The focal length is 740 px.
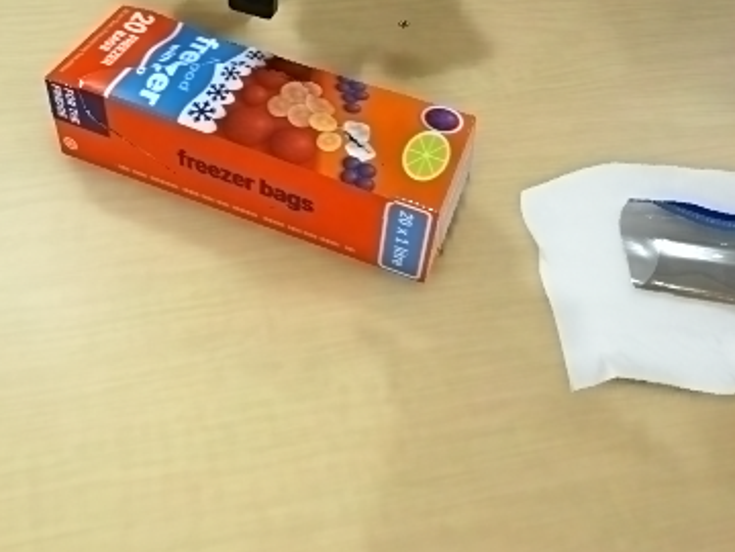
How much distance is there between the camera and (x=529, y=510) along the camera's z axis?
0.320 metres

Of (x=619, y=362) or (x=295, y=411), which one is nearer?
(x=295, y=411)

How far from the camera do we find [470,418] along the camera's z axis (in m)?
0.343

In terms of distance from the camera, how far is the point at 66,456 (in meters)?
0.306

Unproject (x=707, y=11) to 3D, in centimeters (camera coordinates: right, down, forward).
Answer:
(26.9, -21.0, 59.4)

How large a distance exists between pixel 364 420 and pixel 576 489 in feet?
0.314

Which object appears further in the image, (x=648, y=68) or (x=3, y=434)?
(x=648, y=68)

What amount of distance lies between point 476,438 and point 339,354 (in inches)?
2.88

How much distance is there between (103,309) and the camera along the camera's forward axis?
35.2cm

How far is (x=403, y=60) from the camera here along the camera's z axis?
50.6 centimetres

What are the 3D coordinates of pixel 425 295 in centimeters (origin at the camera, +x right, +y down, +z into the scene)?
(3.0, 1.0, 38.3)

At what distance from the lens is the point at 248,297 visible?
36.8 cm

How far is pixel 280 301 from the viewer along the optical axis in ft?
1.209

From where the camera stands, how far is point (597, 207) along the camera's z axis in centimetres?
43.0

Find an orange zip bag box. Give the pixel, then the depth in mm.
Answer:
[223,150], 362 mm

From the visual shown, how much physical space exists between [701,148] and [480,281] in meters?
0.199

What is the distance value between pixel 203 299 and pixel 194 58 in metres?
0.133

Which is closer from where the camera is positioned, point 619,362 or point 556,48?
point 619,362
